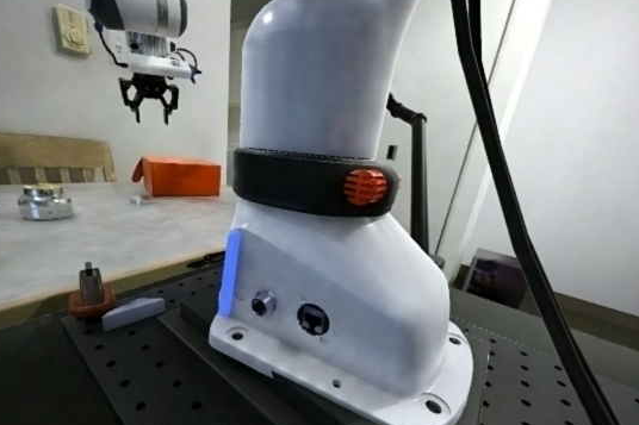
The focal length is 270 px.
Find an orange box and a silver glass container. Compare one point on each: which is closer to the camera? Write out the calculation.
Orange box: pixel (196, 180), depth ≈ 86.4 cm
Silver glass container: pixel (56, 208), depth ≈ 52.7 cm
Comparison: 52.7 < 86.4
Answer: silver glass container
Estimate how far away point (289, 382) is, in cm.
16.7
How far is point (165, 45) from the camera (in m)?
0.649
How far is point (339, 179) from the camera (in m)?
0.160
